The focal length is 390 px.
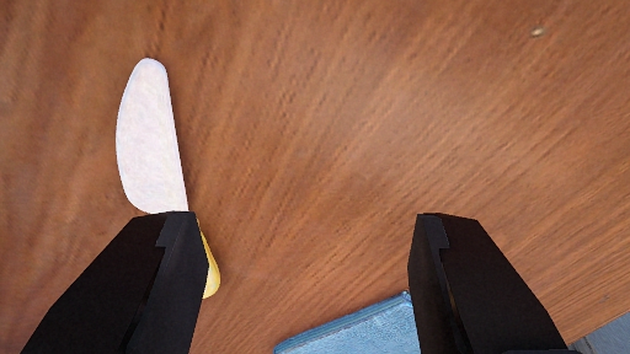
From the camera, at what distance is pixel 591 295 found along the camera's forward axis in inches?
8.43

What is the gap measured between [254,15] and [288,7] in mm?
11

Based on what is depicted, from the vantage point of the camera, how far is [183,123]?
15.0 cm

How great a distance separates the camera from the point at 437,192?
0.555 feet

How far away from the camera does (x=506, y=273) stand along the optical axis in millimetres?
68

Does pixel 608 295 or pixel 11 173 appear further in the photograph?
pixel 608 295

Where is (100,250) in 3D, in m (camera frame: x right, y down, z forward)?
(-0.110, 0.037, 0.197)

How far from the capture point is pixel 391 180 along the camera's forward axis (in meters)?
0.165

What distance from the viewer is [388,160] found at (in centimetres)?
15.9

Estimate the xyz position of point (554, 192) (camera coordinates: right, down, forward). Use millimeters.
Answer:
(104, 7, 168)

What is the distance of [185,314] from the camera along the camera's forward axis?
0.261ft

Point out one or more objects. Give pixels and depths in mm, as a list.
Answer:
- toy knife (148, 160): 155 mm

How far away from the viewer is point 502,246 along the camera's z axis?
7.49 inches

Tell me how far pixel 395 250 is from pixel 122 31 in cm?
15.0

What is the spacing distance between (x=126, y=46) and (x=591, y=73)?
0.527 feet

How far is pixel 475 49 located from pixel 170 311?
120mm

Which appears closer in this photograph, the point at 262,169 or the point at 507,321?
the point at 507,321

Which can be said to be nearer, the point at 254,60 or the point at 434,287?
the point at 434,287
